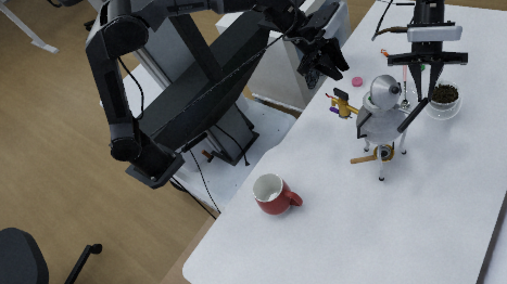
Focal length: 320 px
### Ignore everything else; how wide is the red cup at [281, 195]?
11.2cm

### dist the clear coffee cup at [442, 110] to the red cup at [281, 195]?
47.0cm

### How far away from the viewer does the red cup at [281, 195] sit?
79.6cm

